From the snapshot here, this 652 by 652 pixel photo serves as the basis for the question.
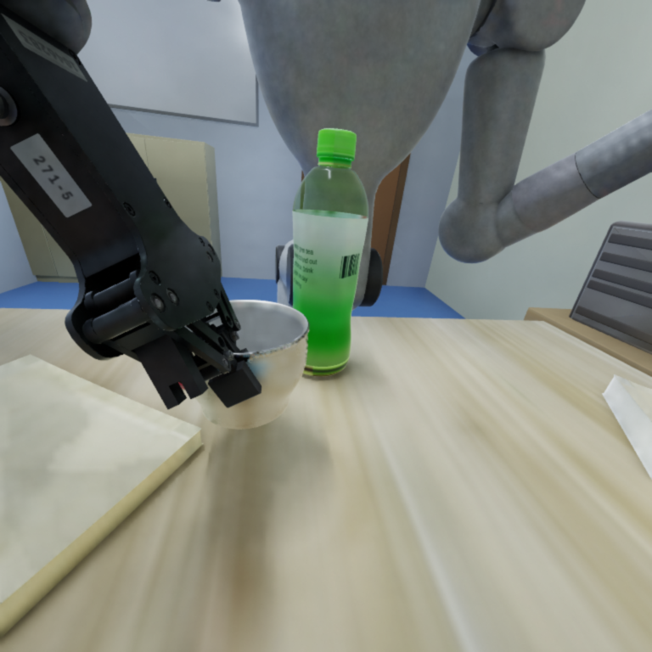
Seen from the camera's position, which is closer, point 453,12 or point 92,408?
point 92,408

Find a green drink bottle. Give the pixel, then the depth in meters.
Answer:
(320, 279), 0.251 meters

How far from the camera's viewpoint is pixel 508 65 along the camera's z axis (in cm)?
38.8

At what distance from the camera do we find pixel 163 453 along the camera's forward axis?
0.593ft

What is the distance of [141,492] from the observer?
0.545 ft

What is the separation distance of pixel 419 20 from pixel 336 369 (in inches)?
14.52

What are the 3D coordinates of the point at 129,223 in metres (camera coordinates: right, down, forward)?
(-0.062, -0.032, 0.093)

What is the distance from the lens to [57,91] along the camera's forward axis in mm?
84

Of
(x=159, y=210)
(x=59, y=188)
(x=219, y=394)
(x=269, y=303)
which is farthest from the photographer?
(x=269, y=303)

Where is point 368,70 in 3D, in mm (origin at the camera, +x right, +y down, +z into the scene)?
(46, -274, 313)

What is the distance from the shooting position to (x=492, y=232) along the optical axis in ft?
1.61

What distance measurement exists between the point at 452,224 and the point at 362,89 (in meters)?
0.29

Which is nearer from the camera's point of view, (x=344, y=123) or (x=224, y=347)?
(x=224, y=347)

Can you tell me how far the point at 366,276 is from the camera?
0.47 meters

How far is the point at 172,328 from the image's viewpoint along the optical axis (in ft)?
0.29

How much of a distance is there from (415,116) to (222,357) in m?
0.39

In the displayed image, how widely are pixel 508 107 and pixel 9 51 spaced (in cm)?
53.2

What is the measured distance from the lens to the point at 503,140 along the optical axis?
43.3 cm
